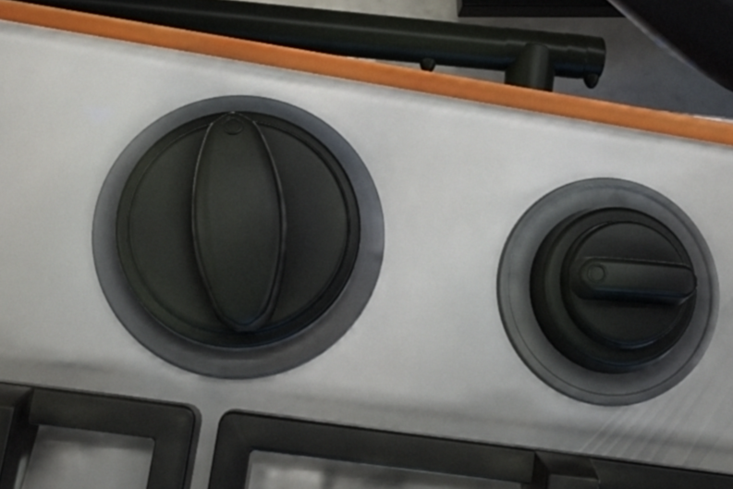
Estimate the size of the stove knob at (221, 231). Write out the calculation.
True size ≈ 4.8 cm
Opposite edges: (114, 231), (361, 231)
Size in the image = 361 − 114 = 247 px
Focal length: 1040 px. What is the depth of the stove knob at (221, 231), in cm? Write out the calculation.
Distance = focal length × true size ÷ size in the image = 1040 × 4.8 ÷ 247 = 20.2 cm
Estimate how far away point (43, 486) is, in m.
0.20
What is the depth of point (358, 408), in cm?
21.5
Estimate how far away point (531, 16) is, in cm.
86.5
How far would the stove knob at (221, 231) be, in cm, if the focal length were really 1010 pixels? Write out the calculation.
Distance = focal length × true size ÷ size in the image = 1010 × 4.8 ÷ 247 = 19.6 cm
